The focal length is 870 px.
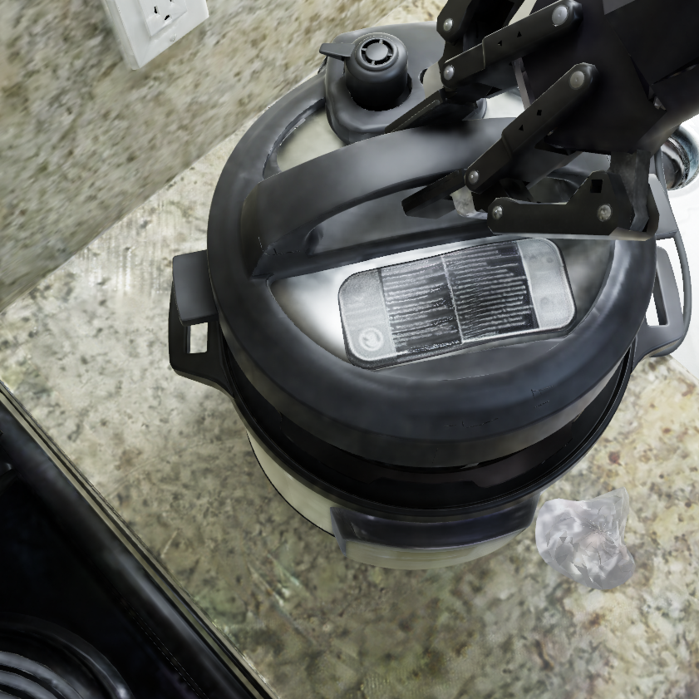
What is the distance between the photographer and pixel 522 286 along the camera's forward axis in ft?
1.306

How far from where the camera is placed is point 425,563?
21.07 inches

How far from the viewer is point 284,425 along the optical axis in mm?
455

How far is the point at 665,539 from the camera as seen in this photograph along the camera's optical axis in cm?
63.1

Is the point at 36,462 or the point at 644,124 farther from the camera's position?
the point at 36,462

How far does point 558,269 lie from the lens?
0.403 metres

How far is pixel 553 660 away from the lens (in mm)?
603

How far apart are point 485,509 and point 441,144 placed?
0.192 m

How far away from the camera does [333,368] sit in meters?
0.383

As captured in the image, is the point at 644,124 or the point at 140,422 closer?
the point at 644,124

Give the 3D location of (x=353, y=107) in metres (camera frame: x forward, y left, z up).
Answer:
(0.424, -0.002, 0.119)

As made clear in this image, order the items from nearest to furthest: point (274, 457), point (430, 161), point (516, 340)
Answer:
point (430, 161), point (516, 340), point (274, 457)

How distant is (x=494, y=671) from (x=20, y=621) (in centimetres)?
31.6

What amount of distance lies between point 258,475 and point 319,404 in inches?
10.94

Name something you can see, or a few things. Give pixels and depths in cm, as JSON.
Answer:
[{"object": "crumpled wrap", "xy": [585, 556], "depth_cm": 61.1}]

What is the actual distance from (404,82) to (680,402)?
37.5cm

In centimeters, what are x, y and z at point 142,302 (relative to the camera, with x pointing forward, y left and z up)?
(70.0, 16.6, 3.7)

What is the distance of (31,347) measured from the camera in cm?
68.7
